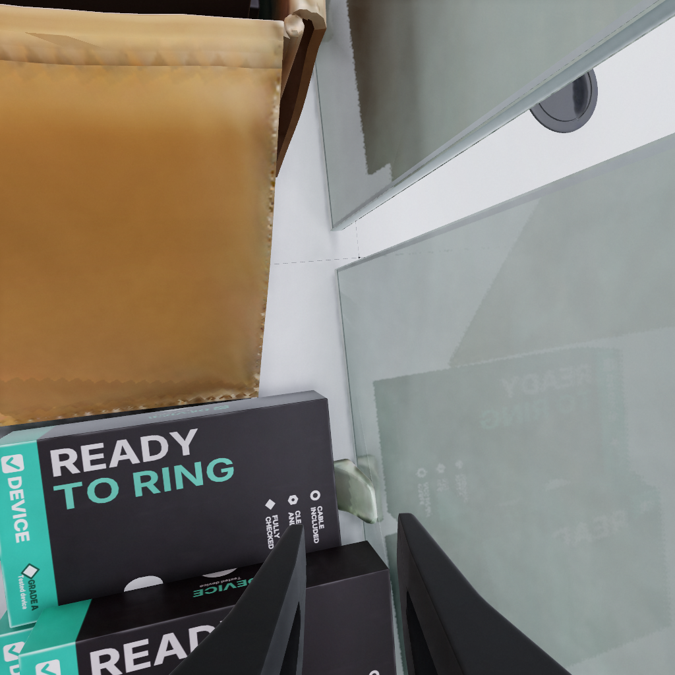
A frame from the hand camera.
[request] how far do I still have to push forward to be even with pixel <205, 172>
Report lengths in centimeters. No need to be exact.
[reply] 10 cm
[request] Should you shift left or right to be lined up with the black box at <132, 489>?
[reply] Left
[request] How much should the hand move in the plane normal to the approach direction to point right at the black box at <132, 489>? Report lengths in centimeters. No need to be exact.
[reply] 13 cm left, then 11 cm down
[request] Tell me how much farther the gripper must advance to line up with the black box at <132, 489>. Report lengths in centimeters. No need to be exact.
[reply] 15 cm
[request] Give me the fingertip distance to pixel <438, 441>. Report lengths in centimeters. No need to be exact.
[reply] 12 cm
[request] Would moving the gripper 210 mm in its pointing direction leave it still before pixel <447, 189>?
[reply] Yes
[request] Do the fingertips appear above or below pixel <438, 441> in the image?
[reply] Below
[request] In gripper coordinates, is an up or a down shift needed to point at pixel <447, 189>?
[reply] Up
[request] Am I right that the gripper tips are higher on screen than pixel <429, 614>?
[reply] Yes
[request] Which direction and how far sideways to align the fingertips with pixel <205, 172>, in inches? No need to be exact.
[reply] 2 in left
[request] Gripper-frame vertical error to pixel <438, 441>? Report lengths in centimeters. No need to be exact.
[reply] 4 cm down
